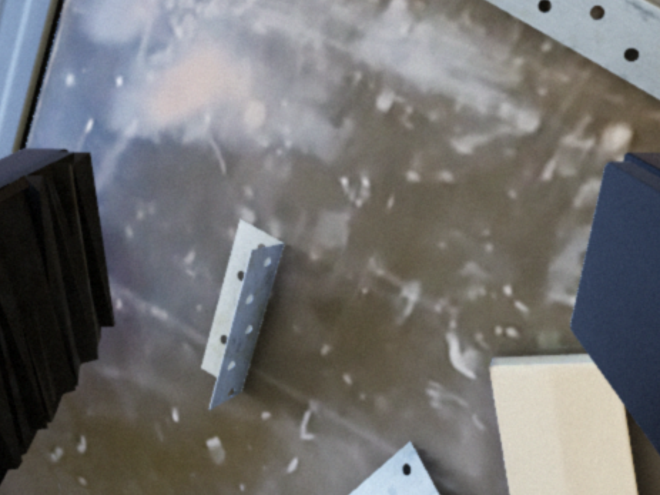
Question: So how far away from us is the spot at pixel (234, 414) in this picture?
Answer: In camera coordinates, the spot at pixel (234, 414) has a depth of 334 millimetres.

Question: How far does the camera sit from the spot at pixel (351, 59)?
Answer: The spot at pixel (351, 59) sits 284 millimetres from the camera.

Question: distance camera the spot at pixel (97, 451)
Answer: By my estimate, the spot at pixel (97, 451) is 382 millimetres from the camera.

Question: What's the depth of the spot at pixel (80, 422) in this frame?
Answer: By my estimate, the spot at pixel (80, 422) is 386 millimetres from the camera.

